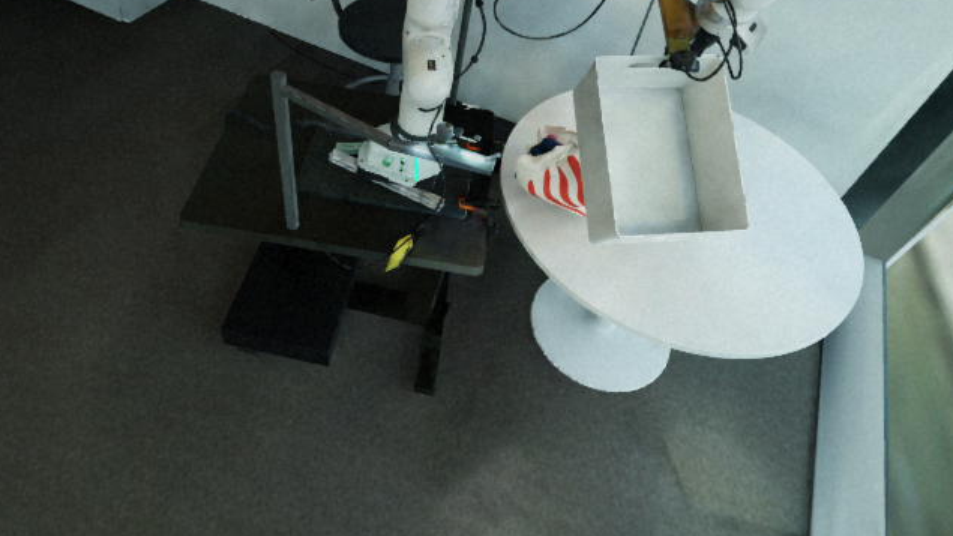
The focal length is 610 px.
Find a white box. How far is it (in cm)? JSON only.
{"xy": [638, 120], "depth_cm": 138.7}
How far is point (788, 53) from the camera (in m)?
2.252
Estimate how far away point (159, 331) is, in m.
2.143
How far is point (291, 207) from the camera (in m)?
1.453
